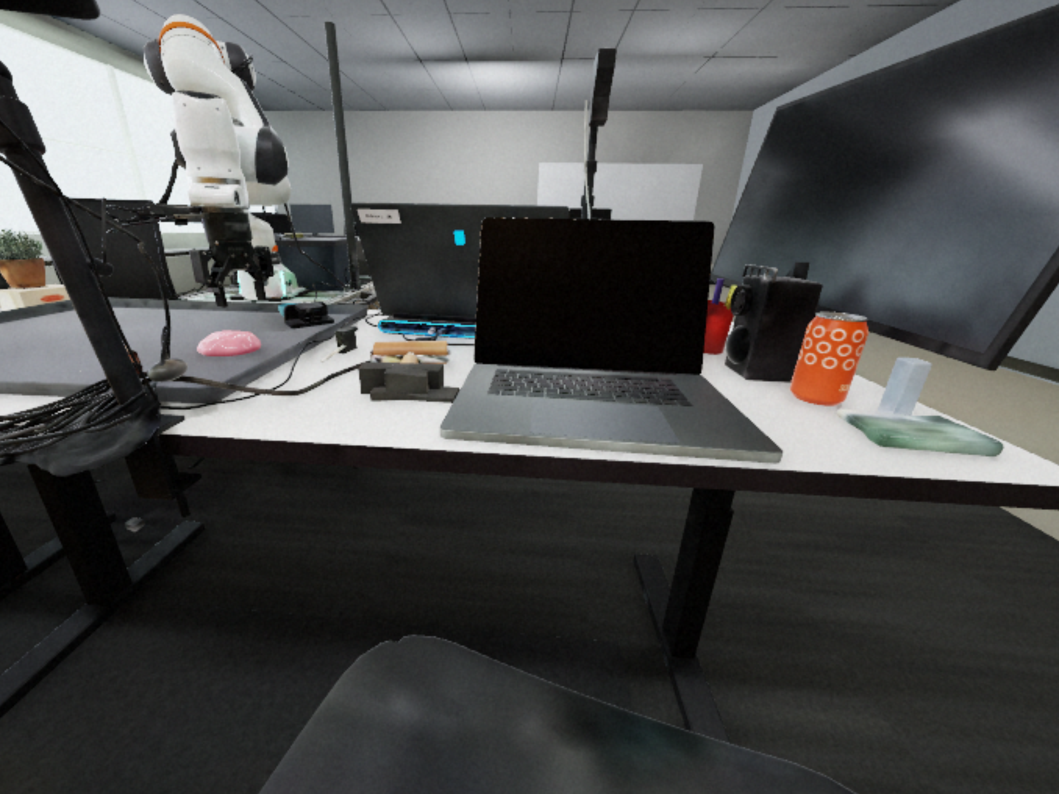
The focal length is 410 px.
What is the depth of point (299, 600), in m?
1.154
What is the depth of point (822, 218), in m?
0.745
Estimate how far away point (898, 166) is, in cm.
61.9
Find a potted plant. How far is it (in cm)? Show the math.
Location: (22, 269)
Opposite edges: (16, 239), (16, 289)
Size in pixels = 289 - 239 = 50 px
Real size ≈ 13.1 cm
Depth = focal length · real size / size in pixels = 410 · 13.1 / 50 = 107.4 cm
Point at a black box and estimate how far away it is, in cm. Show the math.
Location: (780, 318)
Opposite edges: (748, 379), (782, 276)
Size in pixels = √((782 - 748)² + (379 - 276)²) = 108 px
Real size ≈ 16.1 cm
Depth = focal length · real size / size in pixels = 410 · 16.1 / 108 = 61.1 cm
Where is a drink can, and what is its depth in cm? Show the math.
Location: (845, 336)
Opposite edges: (815, 404), (842, 312)
Size in pixels = √((842 - 815)² + (404 - 312)²) = 96 px
Real size ≈ 13.2 cm
Depth = focal length · real size / size in pixels = 410 · 13.2 / 96 = 56.4 cm
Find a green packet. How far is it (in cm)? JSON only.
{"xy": [892, 425], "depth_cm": 49.3}
